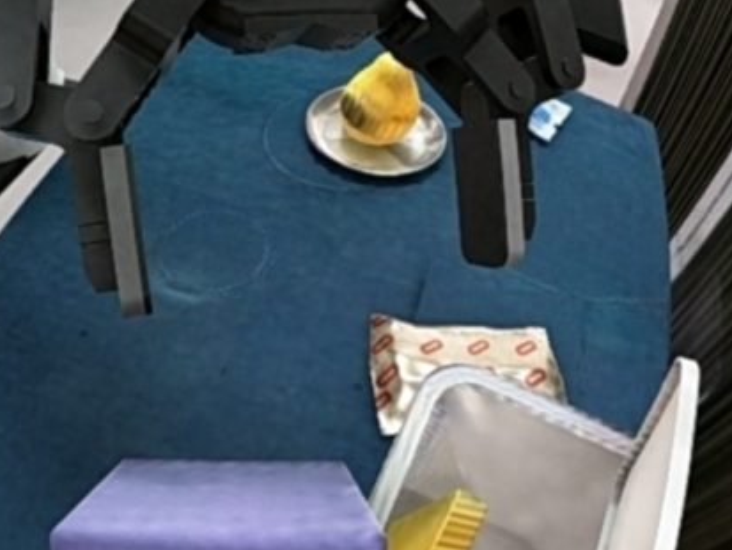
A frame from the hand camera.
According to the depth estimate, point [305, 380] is 464 mm from the camera.
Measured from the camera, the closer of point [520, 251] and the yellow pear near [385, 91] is point [520, 251].
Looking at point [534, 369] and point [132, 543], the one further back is point [534, 369].
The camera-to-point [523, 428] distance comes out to 312 mm.
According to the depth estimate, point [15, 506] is 370 mm from the camera.
